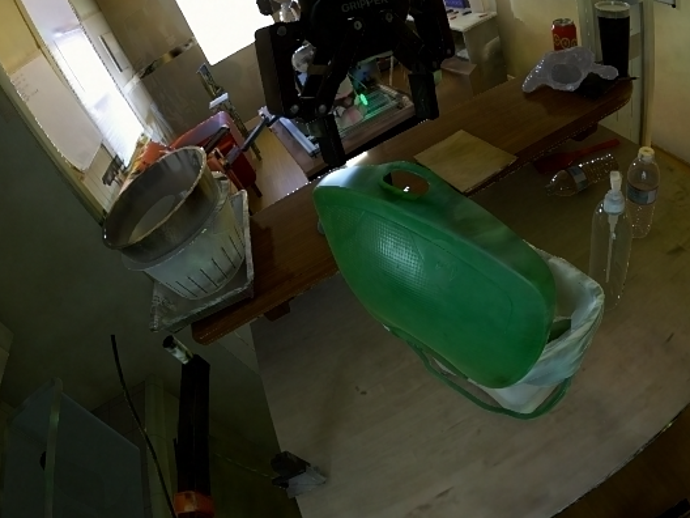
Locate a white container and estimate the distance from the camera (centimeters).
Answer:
(221,250), 70.3 centimeters

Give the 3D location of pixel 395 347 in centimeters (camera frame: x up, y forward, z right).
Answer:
(-16.3, 71.7, 9.0)

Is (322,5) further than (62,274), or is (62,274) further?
(62,274)

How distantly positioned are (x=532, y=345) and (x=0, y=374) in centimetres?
100.7

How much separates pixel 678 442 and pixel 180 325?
1.574 meters

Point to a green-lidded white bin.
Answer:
(439, 283)

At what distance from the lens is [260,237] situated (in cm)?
82.8

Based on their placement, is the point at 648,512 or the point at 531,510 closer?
the point at 531,510

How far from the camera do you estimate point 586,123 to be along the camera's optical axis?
0.695 m

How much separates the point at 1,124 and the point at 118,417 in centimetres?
76.3

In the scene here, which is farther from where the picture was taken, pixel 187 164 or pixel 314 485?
pixel 187 164

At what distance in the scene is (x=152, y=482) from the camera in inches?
28.21

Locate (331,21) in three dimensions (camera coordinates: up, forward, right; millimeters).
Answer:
(144, 213, -12)

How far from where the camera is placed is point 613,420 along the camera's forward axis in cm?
46.0

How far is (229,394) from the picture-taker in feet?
3.581

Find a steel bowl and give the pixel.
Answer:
(183, 179)

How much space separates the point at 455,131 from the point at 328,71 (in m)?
0.668

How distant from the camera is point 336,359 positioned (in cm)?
75.3

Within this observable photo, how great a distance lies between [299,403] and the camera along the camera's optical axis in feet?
2.359

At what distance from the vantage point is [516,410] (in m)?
0.496
